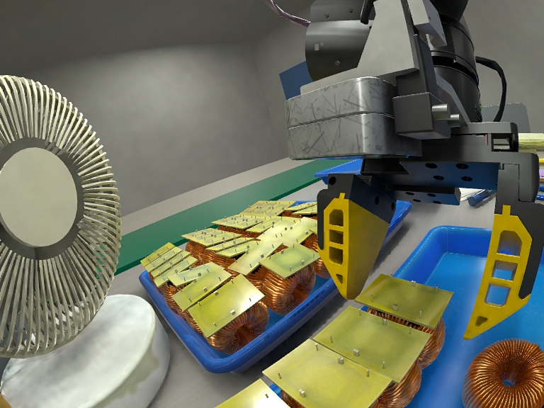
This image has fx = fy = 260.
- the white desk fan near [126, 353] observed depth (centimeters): 15.0
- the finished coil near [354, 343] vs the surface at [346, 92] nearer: surface at [346, 92]
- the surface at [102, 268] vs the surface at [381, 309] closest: surface at [381, 309]
